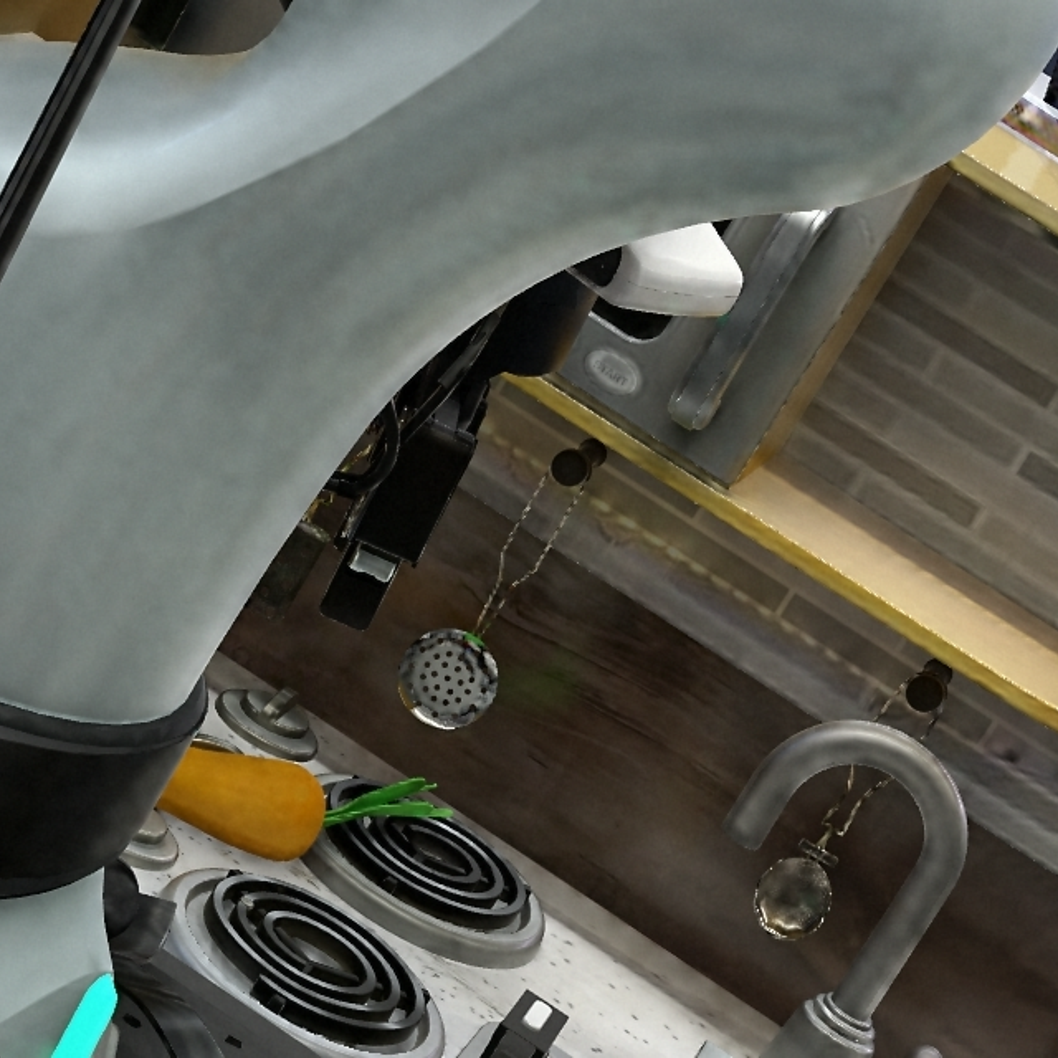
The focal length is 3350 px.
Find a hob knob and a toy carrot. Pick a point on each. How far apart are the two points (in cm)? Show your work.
Hob knob: at (291, 724), depth ≈ 158.8 cm
Toy carrot: at (268, 829), depth ≈ 145.5 cm
Difference across the image ≈ 3.8 cm
Depth difference = 158.8 - 145.5 = 13.3 cm
Total distance = sqrt(difference across the image^2 + depth difference^2) = sqrt(3.8^2 + 13.3^2) = 13.8 cm
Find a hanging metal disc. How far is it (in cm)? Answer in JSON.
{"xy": [797, 906], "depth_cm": 155.2}
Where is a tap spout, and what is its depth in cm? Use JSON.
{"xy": [795, 769], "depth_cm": 143.5}
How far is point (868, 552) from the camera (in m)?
1.47
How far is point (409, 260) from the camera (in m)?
0.58
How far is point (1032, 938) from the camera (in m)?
1.58
